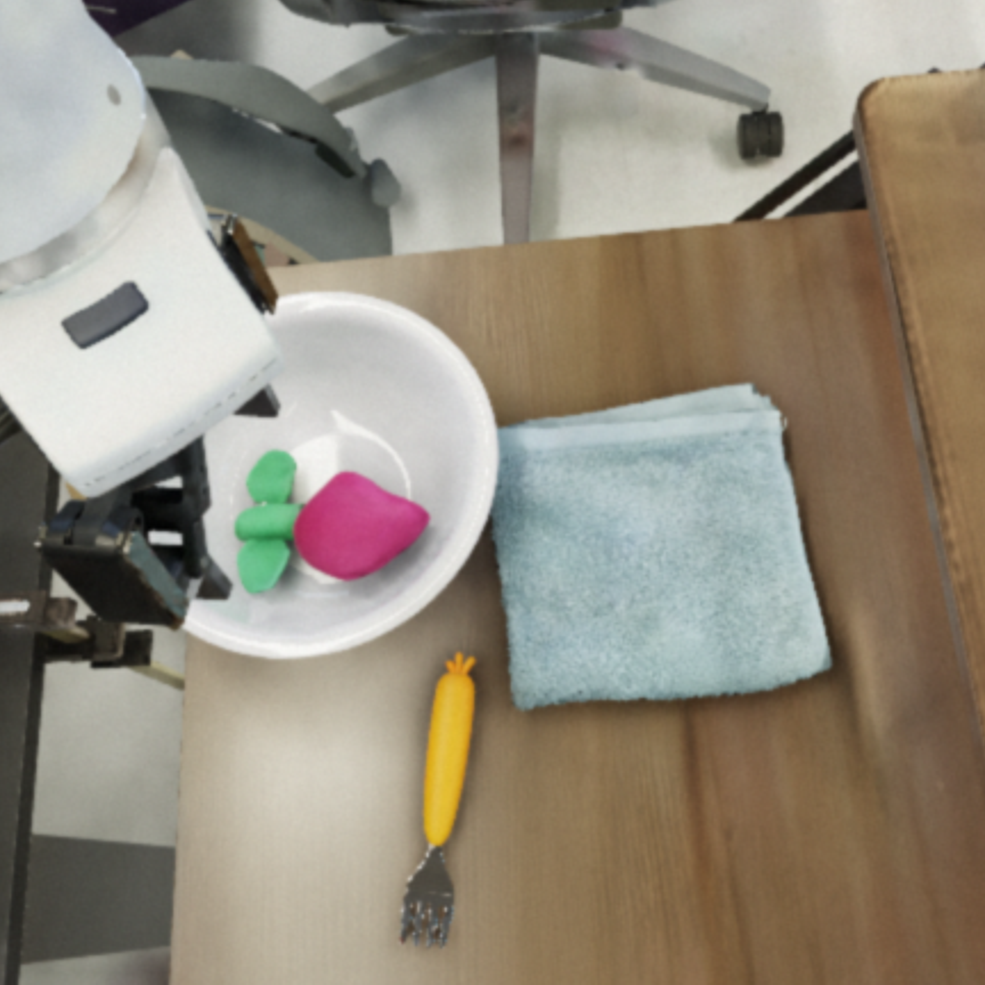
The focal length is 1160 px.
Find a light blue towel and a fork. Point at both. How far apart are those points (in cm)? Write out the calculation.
Light blue towel: pixel (692, 605), depth ~ 63.3 cm
Fork: pixel (443, 769), depth ~ 61.4 cm
Difference in the image plane ~ 15.8 cm
Depth difference = 63.3 - 61.4 = 1.9 cm
Distance = sqrt(difference in the image plane**2 + depth difference**2) = sqrt(15.8**2 + 1.9**2) = 15.9 cm
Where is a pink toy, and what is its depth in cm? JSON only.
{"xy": [343, 530], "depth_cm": 63.6}
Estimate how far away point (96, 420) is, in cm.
28.7
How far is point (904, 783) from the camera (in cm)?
61.2
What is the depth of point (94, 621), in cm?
67.9
